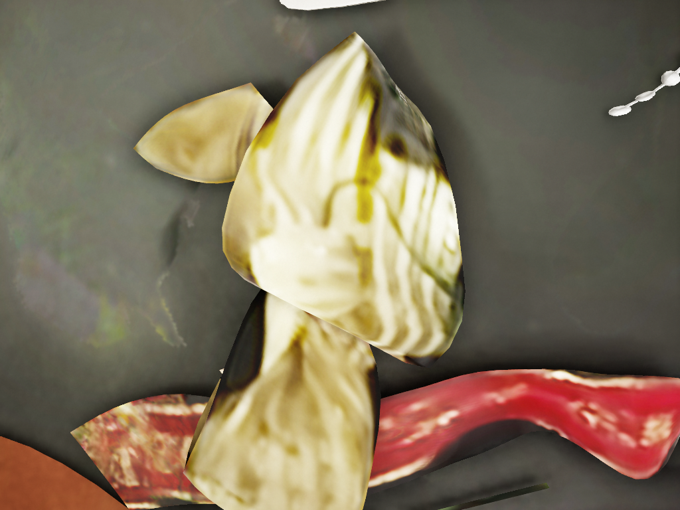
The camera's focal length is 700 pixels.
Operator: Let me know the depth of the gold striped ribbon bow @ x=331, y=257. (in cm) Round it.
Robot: 14 cm
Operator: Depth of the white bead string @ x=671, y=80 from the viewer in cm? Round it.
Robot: 15 cm
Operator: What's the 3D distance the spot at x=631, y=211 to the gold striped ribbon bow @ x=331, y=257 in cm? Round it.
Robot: 7 cm
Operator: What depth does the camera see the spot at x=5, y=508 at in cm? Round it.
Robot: 21 cm
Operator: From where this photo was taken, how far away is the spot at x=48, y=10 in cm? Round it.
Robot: 20 cm
